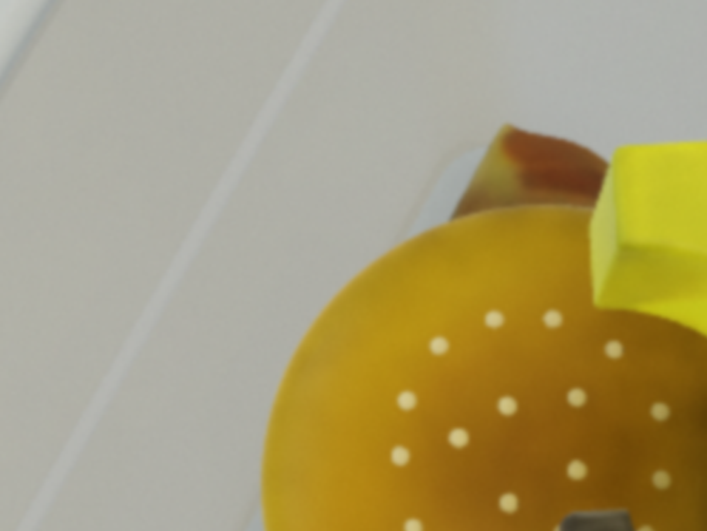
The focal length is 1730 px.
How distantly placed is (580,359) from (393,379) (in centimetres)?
2.3

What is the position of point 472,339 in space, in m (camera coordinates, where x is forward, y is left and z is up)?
(0.208, -0.014, -0.009)

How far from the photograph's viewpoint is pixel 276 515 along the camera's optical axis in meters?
0.21

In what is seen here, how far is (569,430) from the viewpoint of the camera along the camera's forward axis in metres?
0.20

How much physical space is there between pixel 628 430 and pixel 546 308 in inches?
0.70

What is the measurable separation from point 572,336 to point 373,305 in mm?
25

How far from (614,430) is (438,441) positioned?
0.069ft

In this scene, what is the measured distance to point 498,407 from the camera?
0.20 metres

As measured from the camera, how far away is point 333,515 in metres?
0.21

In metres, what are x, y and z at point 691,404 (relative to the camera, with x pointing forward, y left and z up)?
(0.206, -0.041, -0.017)

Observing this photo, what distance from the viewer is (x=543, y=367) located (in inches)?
8.11

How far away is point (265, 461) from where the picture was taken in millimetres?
216

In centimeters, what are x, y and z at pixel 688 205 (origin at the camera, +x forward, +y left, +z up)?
(16.3, -3.2, 0.6)

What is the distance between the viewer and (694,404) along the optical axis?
0.676ft

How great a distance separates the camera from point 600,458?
20.3cm

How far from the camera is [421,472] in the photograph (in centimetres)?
20.4
